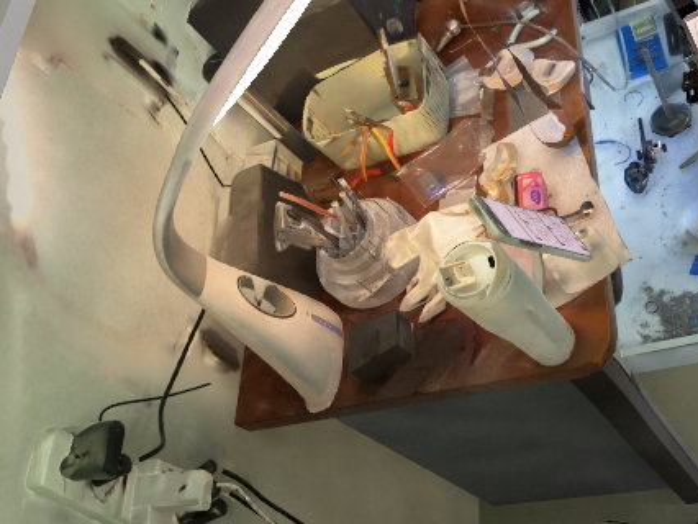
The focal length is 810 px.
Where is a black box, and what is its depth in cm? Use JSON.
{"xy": [379, 346], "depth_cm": 109.0}
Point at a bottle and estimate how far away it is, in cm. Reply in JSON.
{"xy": [530, 316], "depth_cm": 90.1}
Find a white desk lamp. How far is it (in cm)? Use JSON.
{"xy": [276, 329], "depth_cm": 105.5}
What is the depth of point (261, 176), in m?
1.273
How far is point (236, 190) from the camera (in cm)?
127.3
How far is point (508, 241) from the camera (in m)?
0.899
